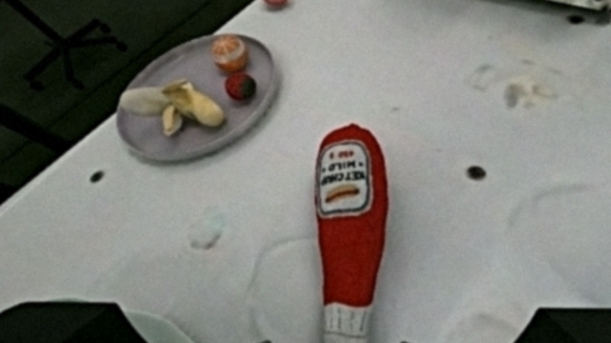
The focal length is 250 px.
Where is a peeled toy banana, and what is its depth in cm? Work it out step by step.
Position in the image: (205, 111)
Edges: (134, 115), (212, 100)
Size in pixels = √((212 - 134)² + (115 - 100)²) = 79 px
True size ≈ 10.7 cm
Distance from the camera = focal length × true size / size in pixels = 250 × 10.7 / 79 = 33.9 cm
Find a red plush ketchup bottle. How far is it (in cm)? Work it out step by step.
Position in the image: (354, 256)
Edges: (319, 248), (383, 248)
Size in pixels = 383 - 319 = 64 px
True size ≈ 5.9 cm
Distance from the camera = focal length × true size / size in pixels = 250 × 5.9 / 64 = 23.0 cm
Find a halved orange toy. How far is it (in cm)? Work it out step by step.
Position in the image: (229, 59)
Edges: (216, 66), (241, 41)
Size in pixels = √((241 - 216)² + (66 - 41)²) = 35 px
True size ≈ 5.7 cm
Distance from the camera = focal length × true size / size in pixels = 250 × 5.7 / 35 = 40.7 cm
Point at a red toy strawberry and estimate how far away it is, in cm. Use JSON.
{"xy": [235, 84], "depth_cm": 36.7}
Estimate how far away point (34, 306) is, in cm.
4.7
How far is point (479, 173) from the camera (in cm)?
28.6
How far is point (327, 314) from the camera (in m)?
0.21
